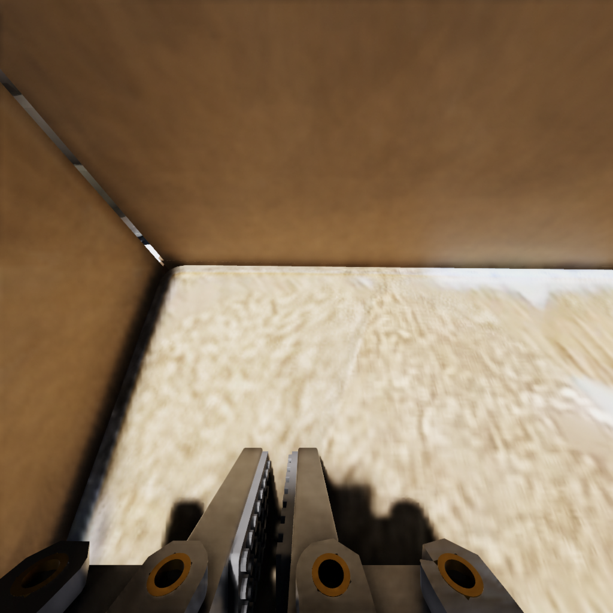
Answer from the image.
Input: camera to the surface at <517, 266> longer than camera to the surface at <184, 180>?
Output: yes
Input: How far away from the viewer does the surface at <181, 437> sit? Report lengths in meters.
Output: approx. 0.08 m
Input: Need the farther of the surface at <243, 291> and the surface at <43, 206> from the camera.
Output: the surface at <243, 291>
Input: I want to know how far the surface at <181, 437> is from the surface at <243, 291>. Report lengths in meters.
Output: approx. 0.06 m
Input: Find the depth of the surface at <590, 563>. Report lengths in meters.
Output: approx. 0.07 m
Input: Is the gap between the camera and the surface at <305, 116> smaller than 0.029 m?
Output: no
